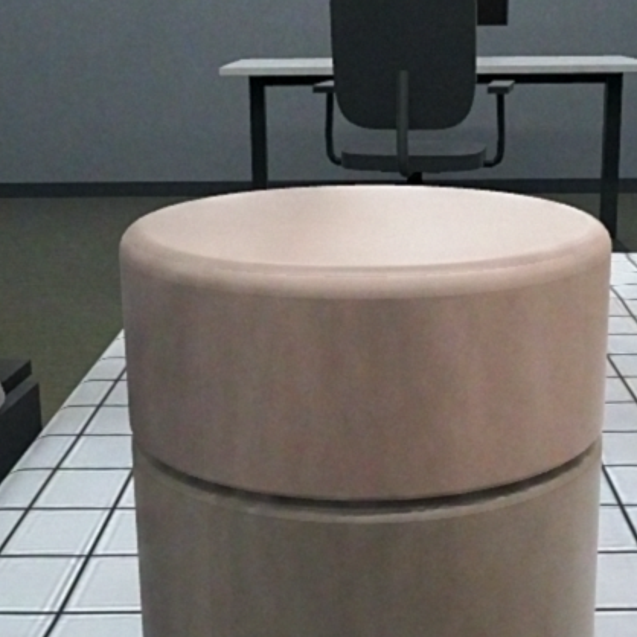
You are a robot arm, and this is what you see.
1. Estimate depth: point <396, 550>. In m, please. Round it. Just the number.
0.13
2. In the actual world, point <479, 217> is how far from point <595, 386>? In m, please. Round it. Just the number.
0.03
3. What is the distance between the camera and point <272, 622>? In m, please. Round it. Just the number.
0.14
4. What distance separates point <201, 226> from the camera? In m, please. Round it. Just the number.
0.15
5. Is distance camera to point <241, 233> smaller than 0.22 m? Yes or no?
yes
